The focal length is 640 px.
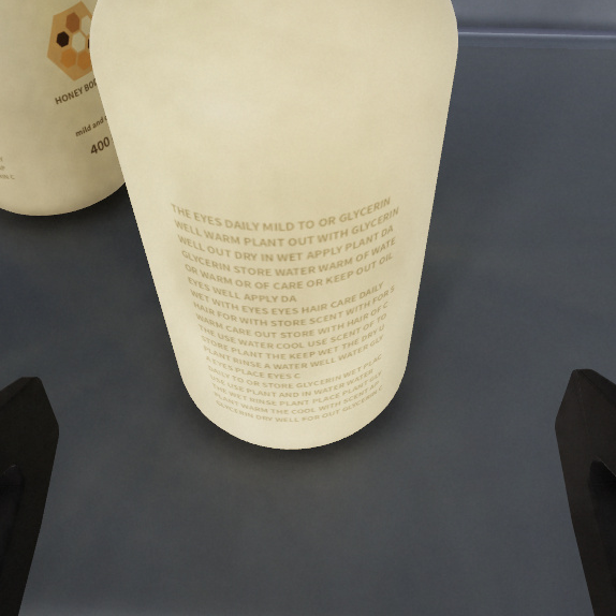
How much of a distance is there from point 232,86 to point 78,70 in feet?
0.488

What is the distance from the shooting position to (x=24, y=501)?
102 millimetres

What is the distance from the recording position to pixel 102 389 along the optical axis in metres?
0.209

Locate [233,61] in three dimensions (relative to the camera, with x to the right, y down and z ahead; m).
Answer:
(-0.012, -0.038, 0.103)

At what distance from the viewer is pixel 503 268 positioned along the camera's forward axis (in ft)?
0.795

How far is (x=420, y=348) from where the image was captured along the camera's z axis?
217 mm

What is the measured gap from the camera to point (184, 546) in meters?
0.172

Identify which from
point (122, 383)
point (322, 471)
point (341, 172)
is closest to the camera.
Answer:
point (341, 172)

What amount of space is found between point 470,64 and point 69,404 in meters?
0.267

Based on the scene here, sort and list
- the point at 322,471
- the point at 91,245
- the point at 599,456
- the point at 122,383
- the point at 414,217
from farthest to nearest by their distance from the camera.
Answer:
the point at 91,245
the point at 122,383
the point at 322,471
the point at 414,217
the point at 599,456

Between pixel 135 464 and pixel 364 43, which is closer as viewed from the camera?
pixel 364 43

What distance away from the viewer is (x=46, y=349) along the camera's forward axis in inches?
8.67

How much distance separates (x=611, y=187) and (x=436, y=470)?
161 millimetres

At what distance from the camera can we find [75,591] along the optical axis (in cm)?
16.5

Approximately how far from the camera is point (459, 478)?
0.605 feet

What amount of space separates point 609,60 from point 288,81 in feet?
1.013

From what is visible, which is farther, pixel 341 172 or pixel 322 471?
pixel 322 471

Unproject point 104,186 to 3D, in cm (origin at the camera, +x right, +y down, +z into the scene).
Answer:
(-8.1, -4.8, 26.0)

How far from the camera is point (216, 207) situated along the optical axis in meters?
0.119

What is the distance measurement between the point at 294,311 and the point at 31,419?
56 mm

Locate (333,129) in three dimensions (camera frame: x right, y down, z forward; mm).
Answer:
(4, -29, 107)

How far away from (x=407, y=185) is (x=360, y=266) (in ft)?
0.062

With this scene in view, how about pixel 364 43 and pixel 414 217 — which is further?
pixel 414 217
